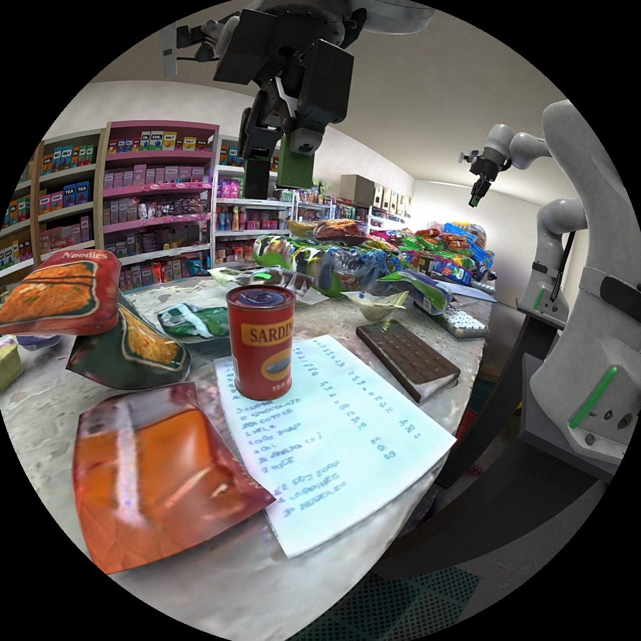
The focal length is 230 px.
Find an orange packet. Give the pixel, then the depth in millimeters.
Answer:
(193, 488), 90 millimeters

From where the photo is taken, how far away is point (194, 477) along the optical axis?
96mm

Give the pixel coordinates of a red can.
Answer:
[265,322]

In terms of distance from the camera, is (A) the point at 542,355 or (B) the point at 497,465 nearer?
(B) the point at 497,465

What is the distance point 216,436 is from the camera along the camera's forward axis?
13.1 cm

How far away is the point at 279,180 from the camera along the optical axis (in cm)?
11.9

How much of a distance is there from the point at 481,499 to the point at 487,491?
17 millimetres

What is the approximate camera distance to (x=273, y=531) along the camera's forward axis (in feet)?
0.283

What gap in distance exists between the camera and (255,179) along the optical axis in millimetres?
174

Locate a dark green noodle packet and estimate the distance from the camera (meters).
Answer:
(153, 352), 0.165 meters

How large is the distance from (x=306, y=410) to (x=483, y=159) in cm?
88.3

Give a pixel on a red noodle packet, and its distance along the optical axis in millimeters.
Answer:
(68, 275), 107 millimeters

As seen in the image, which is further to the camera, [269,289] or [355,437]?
[269,289]

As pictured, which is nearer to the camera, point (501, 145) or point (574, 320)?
point (574, 320)

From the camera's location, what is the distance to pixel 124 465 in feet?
0.262

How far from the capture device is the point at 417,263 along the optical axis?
28.96 inches

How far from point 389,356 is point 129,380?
260 mm

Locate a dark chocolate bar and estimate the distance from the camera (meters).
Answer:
(386, 341), 0.280 meters

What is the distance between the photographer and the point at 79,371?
3.71 inches

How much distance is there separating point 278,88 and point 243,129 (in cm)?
8.6

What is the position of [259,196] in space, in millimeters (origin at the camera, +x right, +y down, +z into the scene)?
(-56, -113, 183)

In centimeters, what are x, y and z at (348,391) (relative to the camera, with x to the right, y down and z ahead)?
(2.6, 6.6, 20.4)
